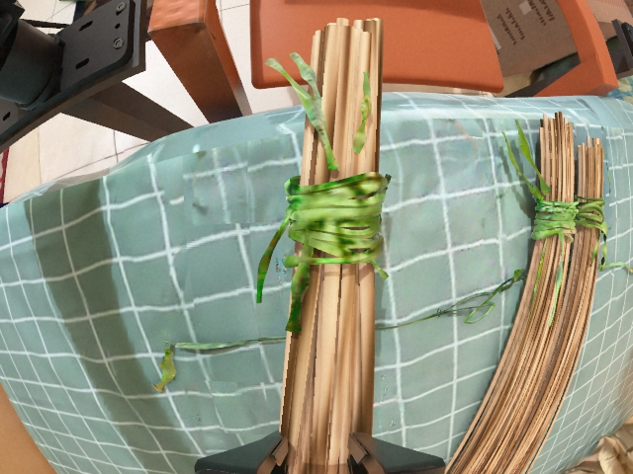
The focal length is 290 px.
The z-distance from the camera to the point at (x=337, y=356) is 0.105 meters.
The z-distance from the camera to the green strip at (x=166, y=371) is 0.190 meters.
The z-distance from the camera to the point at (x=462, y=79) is 0.353 meters.
